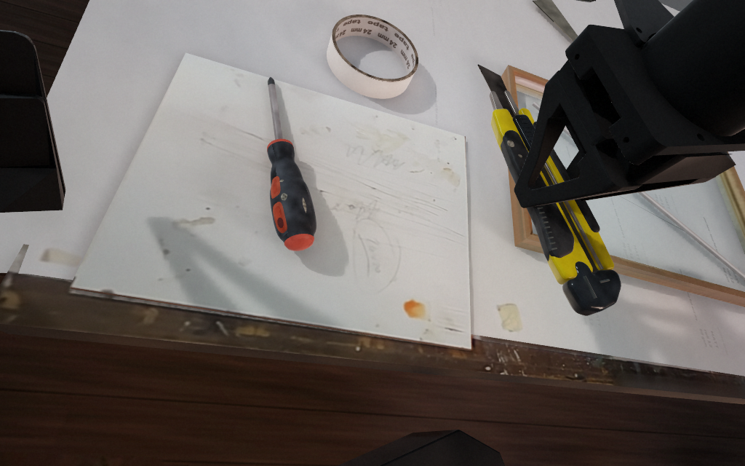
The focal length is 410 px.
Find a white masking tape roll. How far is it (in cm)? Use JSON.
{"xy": [388, 38], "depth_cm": 41.1}
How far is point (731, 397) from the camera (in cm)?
36.5
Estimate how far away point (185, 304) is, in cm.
24.5
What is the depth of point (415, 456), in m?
0.69
